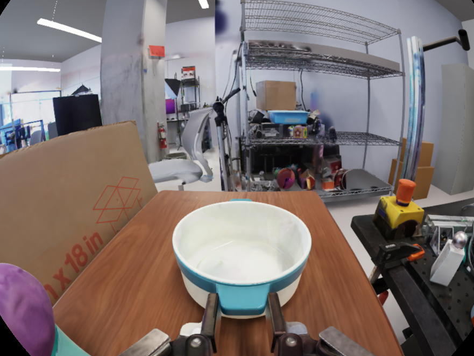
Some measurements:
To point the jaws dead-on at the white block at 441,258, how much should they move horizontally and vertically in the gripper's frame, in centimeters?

right by 27.2 and down by 3.7

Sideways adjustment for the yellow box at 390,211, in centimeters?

right by 27.4

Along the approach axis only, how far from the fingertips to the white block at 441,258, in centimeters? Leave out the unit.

3.0

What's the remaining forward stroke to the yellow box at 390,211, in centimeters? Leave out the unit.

16.9

